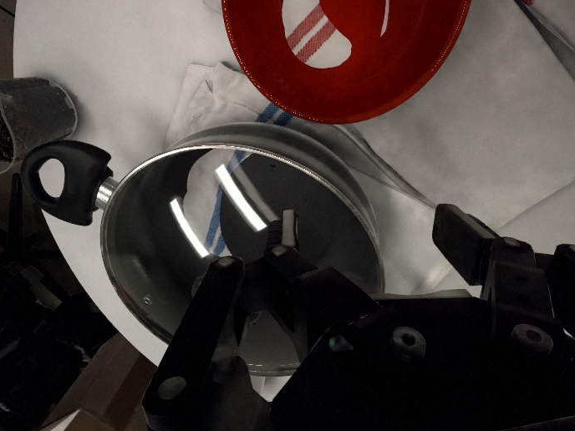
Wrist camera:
I need to know: is the spot at pixel (8, 389) nearer the camera than the red bowl at (399, 4) is? (yes/no) No
Distance of the black pot at (82, 187) from the lens? Answer in centimeters. No need to be exact. 26 cm.
Let me know the depth of the spot at pixel (103, 138). Answer in centimeters. No need to be exact. It's roughly 36 cm from the lens.
